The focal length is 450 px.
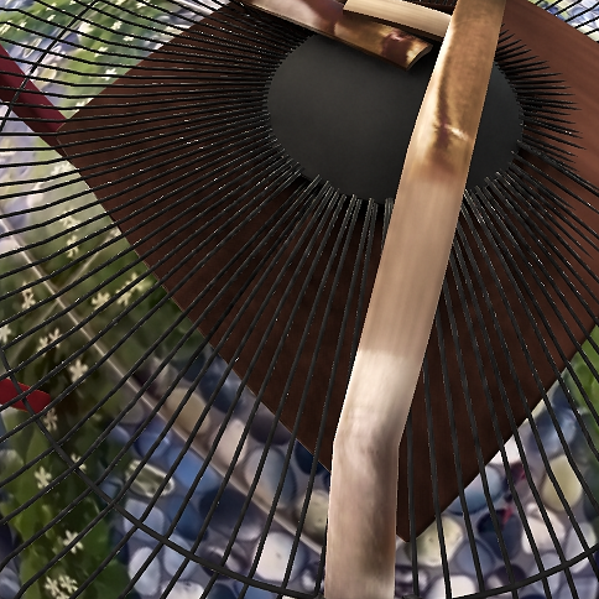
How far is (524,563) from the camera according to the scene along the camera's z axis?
30.3 centimetres

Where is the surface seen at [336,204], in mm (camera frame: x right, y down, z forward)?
(12, -32, 147)

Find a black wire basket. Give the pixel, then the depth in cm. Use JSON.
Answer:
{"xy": [350, 103], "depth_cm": 15.4}

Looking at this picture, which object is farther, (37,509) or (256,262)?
(37,509)

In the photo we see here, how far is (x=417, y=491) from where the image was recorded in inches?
4.60

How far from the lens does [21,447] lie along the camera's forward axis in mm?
385

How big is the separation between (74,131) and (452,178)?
151 mm

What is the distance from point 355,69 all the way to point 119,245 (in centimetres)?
35.1

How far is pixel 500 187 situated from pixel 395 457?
100mm

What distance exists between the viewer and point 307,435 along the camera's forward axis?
0.415ft

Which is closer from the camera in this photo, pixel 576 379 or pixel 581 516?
pixel 576 379

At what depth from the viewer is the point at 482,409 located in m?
0.121

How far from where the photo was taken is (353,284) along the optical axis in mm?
131

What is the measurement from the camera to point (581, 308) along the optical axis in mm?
124

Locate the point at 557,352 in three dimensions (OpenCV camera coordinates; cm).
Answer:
(7.9, 1.7, 12.1)

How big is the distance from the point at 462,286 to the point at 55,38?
8.59 inches

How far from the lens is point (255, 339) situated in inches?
5.41

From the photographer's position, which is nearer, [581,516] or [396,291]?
[396,291]
